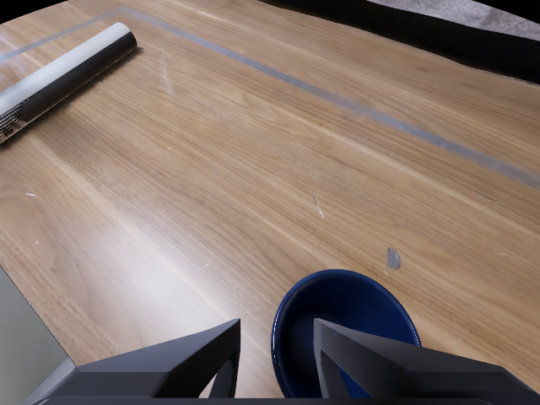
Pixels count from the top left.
- fingertip aim correction toward the spot at pixel <356, 274>: right by 51 millimeters, then up by 13 millimeters
- fingertip approach distance the spot at pixel <405, 170>: 220 millimeters
- required lateral move for the spot at pixel <477, 170>: right
